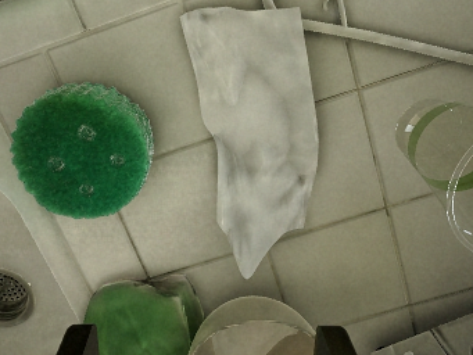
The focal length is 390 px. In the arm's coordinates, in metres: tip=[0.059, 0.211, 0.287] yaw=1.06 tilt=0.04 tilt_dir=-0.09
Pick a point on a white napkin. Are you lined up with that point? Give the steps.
White napkin: pixel (261, 172)
Spot straight below the gripper: (201, 110)
Offset right in the image ≈ 0.049 m
Offset up in the image ≈ -0.051 m
Image right, in the arm's axes = (cos(yaw), sin(yaw)) = (cos(1.06), sin(1.06)) = (0.489, 0.872)
Image up, in the arm's axes = (-sin(yaw), cos(yaw)) = (-0.872, 0.489)
Move = offset right × image right + offset up × image up = 0.049 × (0.489, 0.872) + (-0.051) × (-0.872, 0.489) = (0.068, 0.018) m
New position = tip + move = (0.059, 0.211) + (0.068, 0.018) = (0.127, 0.229) m
Distance to move = √(0.068² + 0.018²) = 0.070 m
Lined up (within 0.02 m)? 0.070 ≥ 0.02, so no
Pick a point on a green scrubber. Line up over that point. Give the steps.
Green scrubber: pixel (104, 162)
Spot straight below the gripper: (201, 110)
Offset right in the image ≈ -0.070 m
Offset up in the image ≈ -0.028 m
Image right, in the arm's axes = (cos(yaw), sin(yaw)) = (cos(1.06), sin(1.06)) = (0.489, 0.872)
Image up, in the arm's axes = (-sin(yaw), cos(yaw)) = (-0.872, 0.489)
Move = offset right × image right + offset up × image up = -0.070 × (0.489, 0.872) + (-0.028) × (-0.872, 0.489) = (-0.010, -0.075) m
New position = tip + move = (0.059, 0.211) + (-0.010, -0.075) = (0.049, 0.136) m
Distance to move = √((-0.010)² + (-0.075)²) = 0.076 m
Lined up already (within 0.02 m)? 0.076 ≥ 0.02, so no
